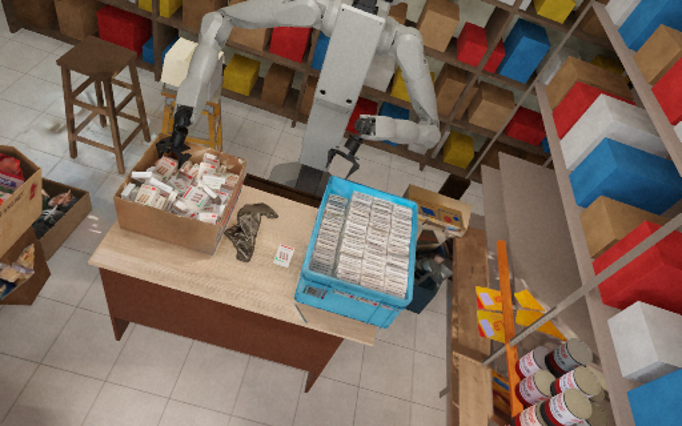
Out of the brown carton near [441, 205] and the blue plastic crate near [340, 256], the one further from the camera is the brown carton.
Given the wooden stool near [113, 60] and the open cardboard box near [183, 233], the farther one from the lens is the wooden stool.
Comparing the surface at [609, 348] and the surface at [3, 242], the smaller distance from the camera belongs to the surface at [609, 348].
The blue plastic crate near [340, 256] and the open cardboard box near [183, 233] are 0.63 m apart.
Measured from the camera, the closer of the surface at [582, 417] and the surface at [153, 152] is the surface at [582, 417].
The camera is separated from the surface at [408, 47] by 1.80 m.
